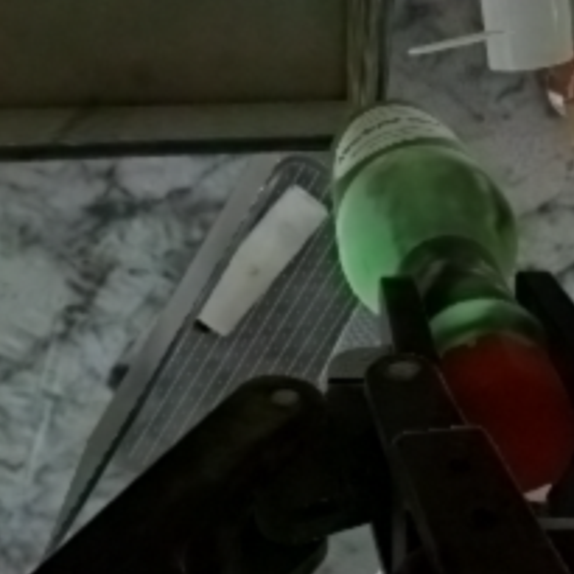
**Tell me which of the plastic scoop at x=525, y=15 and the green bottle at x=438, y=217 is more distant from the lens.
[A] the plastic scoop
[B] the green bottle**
A

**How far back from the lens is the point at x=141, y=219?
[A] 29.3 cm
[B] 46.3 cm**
B

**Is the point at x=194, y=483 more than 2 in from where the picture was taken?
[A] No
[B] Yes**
B

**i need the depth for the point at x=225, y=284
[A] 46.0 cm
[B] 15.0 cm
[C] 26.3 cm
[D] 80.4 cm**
A

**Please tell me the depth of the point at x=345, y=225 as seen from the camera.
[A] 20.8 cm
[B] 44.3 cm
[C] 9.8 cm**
A

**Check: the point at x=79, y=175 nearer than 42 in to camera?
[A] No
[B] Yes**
B

